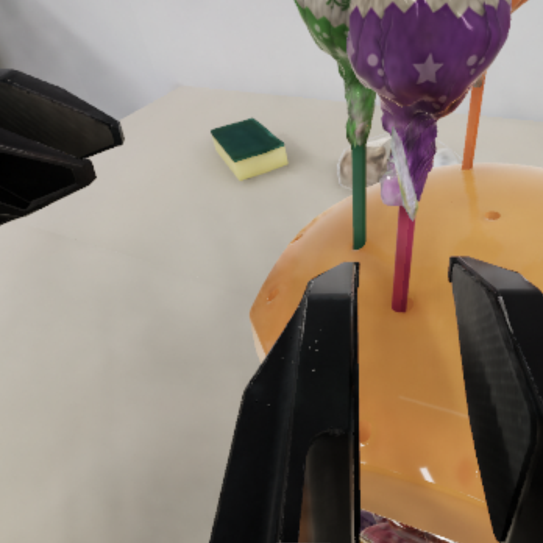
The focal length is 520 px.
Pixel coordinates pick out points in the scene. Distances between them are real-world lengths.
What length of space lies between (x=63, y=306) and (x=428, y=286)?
0.469m

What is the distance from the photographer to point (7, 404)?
17.59 inches

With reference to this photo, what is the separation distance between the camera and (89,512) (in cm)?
35.4

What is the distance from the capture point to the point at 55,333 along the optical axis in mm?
504

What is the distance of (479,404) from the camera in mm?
76

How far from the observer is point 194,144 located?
0.761 meters

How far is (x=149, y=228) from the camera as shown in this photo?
2.006 ft

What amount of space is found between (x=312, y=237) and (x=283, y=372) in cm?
10.4

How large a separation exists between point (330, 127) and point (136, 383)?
17.89 inches

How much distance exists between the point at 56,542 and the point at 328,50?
349 mm

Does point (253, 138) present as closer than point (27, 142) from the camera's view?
No

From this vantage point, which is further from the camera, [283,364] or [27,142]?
[27,142]

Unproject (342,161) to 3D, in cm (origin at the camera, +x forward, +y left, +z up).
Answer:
(57.5, -8.3, 12.2)

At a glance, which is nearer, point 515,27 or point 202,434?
point 202,434

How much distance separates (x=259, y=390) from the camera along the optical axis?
0.070 m

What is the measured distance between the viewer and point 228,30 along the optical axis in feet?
2.710

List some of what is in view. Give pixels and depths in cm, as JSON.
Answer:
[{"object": "purple lollipop", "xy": [417, 19], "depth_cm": 7.6}]

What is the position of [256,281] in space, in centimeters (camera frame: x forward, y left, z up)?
(50.0, 1.1, -1.1)
